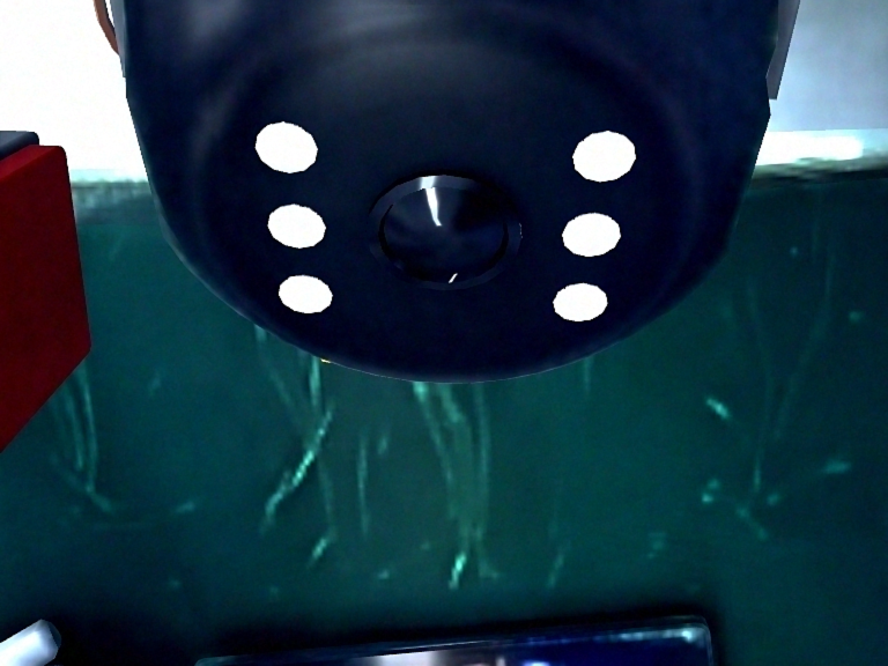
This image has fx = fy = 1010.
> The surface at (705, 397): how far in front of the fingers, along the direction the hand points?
about 17 centimeters
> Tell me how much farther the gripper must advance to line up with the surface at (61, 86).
about 19 centimeters
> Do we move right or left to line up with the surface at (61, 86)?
left
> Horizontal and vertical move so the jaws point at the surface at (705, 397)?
right by 7 centimeters; down by 10 centimeters
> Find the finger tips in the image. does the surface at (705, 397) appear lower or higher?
lower
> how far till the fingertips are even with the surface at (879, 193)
about 18 centimeters
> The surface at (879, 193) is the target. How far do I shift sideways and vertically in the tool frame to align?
right by 11 centimeters; down by 4 centimeters
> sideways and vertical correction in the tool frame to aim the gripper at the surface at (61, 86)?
left by 13 centimeters; down by 2 centimeters
